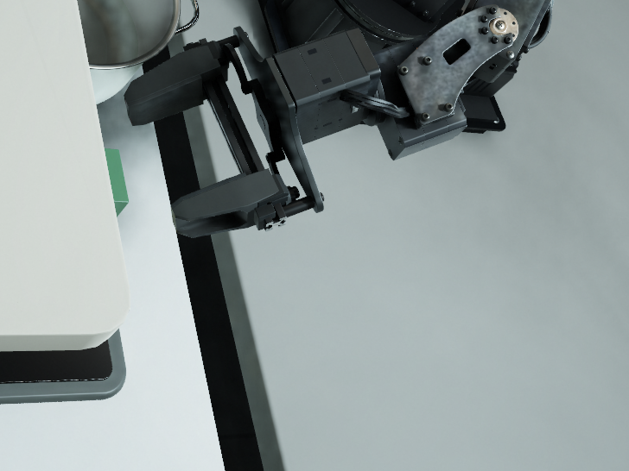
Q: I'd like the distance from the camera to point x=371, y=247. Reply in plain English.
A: The camera is 794 mm from point x=371, y=247.
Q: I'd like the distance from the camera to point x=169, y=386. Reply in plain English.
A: The camera is 511 mm from point x=169, y=386.
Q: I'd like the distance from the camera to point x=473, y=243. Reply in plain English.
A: The camera is 855 mm from point x=473, y=243.
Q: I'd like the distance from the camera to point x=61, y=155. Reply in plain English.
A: The camera is 210 mm from point x=61, y=155.
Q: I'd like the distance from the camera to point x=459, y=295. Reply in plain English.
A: The camera is 818 mm from point x=459, y=295.
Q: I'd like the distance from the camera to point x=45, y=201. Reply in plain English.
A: The camera is 203 mm from point x=45, y=201.
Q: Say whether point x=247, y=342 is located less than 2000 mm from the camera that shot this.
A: Yes.
